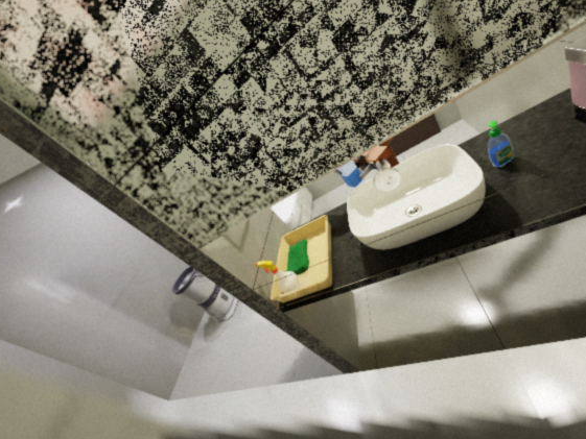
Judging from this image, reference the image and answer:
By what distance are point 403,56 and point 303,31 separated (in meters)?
0.20

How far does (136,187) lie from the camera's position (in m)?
0.74

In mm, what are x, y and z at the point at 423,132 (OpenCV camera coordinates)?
(1321, -879, 2540)

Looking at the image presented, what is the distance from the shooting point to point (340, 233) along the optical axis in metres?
1.18

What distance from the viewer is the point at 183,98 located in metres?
0.57

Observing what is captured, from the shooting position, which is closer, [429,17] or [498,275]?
[429,17]

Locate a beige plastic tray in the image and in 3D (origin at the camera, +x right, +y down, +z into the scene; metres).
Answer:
(321, 228), at (0.145, 0.048, 1.289)

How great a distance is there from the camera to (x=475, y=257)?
1.48 m

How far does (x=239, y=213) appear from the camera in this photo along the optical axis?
0.77 metres

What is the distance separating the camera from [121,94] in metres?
0.57

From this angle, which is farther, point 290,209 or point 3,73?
point 290,209

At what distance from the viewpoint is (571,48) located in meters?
0.48

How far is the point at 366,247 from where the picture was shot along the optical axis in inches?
39.90

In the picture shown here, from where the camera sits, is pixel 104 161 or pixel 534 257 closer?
pixel 104 161

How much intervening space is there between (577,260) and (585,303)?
0.740 ft

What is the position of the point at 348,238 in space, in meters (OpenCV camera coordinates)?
(0.248, 0.084, 1.121)

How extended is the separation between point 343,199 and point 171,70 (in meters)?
2.42

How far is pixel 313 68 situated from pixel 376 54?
120 mm
